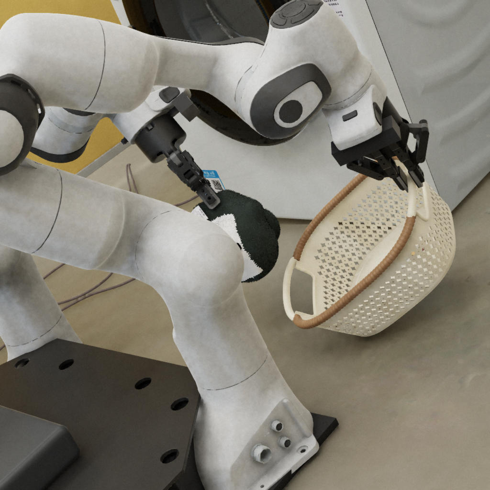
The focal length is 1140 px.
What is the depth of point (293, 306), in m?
1.956
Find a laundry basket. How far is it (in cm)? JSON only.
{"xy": [406, 268], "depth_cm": 163.6}
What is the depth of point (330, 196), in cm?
209.0
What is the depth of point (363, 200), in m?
2.033
